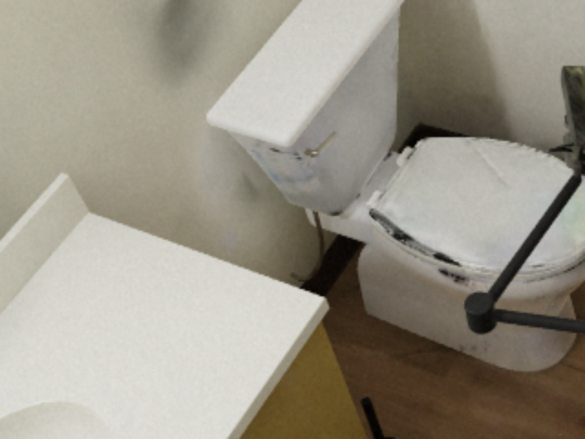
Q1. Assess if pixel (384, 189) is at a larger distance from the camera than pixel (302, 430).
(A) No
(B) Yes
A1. (B)

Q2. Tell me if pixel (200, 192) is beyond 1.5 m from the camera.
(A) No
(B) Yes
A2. (B)

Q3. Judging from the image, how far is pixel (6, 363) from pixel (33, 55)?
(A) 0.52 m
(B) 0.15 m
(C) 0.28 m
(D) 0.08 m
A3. (A)

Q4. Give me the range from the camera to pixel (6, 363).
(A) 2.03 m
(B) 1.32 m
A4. (A)

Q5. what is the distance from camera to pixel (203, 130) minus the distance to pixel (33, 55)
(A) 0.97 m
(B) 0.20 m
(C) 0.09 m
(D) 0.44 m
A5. (D)

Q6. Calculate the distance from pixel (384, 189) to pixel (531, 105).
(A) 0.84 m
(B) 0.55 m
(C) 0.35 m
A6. (B)

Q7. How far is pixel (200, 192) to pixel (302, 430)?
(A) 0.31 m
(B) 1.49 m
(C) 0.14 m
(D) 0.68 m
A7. (D)

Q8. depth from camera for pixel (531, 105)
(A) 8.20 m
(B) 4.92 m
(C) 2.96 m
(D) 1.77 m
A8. (C)

